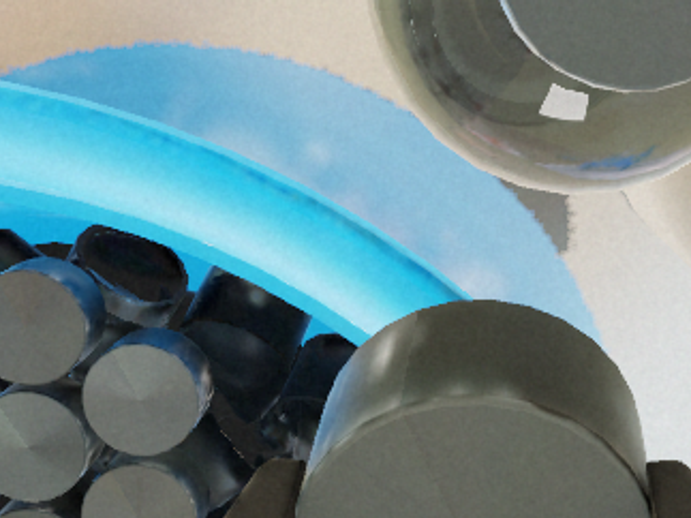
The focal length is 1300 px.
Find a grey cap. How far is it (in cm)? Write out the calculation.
Location: (161, 373)
Endpoints: (101, 438), (195, 344)
Size in pixels = √((195 - 101)² + (438 - 344)²) = 133 px
Physical size ≈ 3.1 cm
Depth = focal length · physical size / size in pixels = 1300 · 3.1 / 133 = 30.3 cm
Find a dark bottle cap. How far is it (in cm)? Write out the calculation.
Location: (63, 320)
Endpoints: (41, 256), (41, 384)
Size in pixels = 384 - 256 = 128 px
Physical size ≈ 3.1 cm
Depth = focal length · physical size / size in pixels = 1300 · 3.1 / 128 = 31.5 cm
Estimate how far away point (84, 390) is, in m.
0.308
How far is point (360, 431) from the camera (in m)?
0.094
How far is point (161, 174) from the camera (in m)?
0.219
